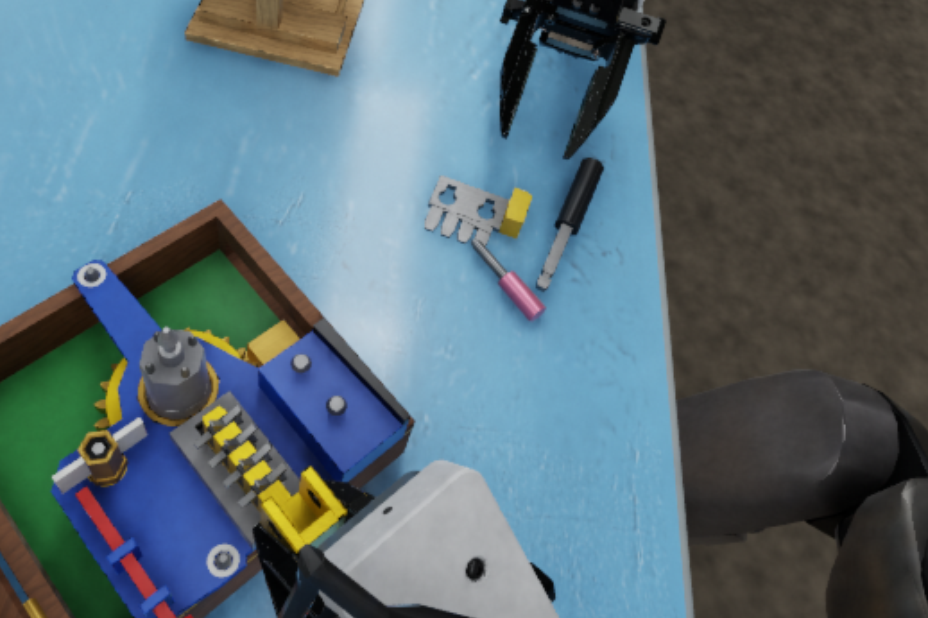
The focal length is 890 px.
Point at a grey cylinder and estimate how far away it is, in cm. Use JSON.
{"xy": [176, 391], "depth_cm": 35.7}
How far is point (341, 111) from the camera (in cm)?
54.9
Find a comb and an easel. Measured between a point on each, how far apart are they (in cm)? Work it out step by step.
Comb: pixel (504, 214), depth ≈ 51.7 cm
Easel: pixel (264, 11), depth ≈ 54.6 cm
Offset in the image plane ≈ 19.1 cm
Depth offset = 54.6 - 51.7 = 2.9 cm
Total distance = √(offset in the image plane² + depth offset²) = √(19.1² + 2.9²) = 19.3 cm
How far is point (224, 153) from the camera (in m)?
0.520
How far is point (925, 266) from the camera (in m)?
1.550
